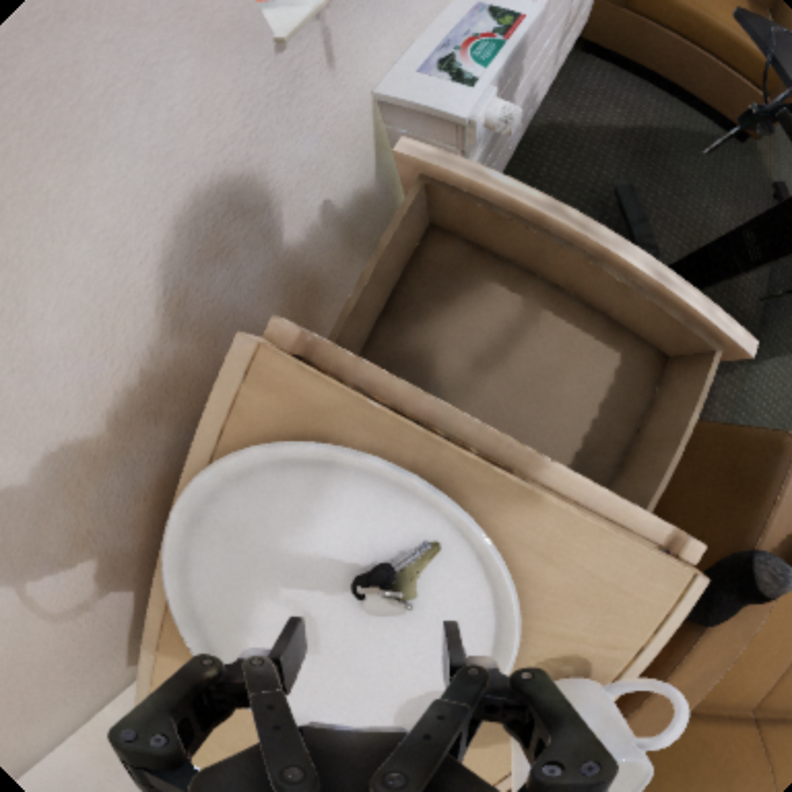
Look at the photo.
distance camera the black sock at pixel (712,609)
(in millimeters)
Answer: 226mm.
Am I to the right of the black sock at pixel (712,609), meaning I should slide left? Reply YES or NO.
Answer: NO.
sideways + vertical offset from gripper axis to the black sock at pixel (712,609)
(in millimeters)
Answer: 299mm to the right, 81mm down.
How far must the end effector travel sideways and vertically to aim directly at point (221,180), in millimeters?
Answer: 136mm to the left, 294mm up.
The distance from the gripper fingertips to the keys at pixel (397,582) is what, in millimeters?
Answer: 59mm.
